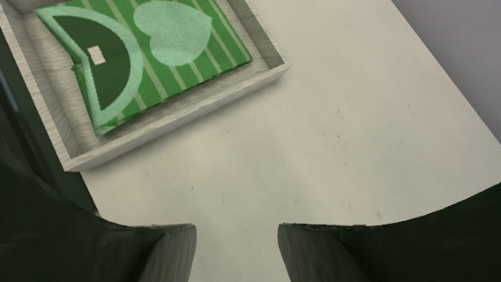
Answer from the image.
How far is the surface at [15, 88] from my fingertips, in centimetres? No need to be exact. 30
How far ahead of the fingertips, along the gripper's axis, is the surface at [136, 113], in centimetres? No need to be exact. 14
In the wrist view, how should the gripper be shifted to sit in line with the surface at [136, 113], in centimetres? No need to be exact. left by 11 / up by 3
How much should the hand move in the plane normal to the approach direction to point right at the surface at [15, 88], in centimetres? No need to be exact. left by 26 / up by 5
